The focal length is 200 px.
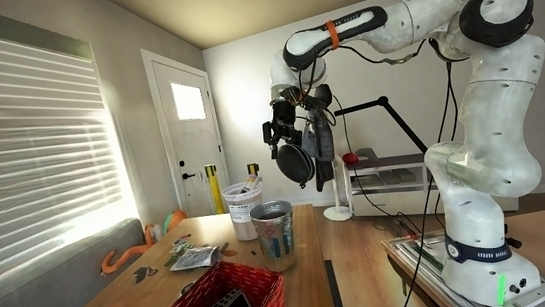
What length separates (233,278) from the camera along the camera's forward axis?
0.340 m

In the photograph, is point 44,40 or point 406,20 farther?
point 44,40

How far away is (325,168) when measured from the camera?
2449mm

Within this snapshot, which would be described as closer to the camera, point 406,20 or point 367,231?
point 406,20

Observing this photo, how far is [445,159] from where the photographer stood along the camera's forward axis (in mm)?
526

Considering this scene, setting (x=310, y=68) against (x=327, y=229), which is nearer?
(x=310, y=68)

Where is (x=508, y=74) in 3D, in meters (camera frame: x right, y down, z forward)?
(0.504, -0.169, 0.435)

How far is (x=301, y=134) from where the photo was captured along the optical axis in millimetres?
653

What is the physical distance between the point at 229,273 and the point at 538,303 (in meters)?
0.726

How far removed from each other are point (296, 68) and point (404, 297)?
160.4 cm

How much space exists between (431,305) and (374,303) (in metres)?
0.877

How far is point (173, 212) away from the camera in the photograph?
1303mm

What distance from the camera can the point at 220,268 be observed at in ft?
1.155

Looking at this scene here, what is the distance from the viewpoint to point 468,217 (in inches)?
19.59

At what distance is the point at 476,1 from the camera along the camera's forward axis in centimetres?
40.9

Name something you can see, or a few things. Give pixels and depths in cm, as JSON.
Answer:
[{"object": "silver metal cup", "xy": [276, 244], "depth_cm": 41.1}, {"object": "black case", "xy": [289, 165], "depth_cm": 51.8}, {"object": "food pouch", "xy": [213, 255], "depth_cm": 50.5}, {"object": "barrier post", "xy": [214, 185], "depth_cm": 182.9}]

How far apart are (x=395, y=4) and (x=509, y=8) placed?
21.0 centimetres

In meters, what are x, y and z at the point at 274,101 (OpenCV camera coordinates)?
(0.008, -0.160, 0.624)
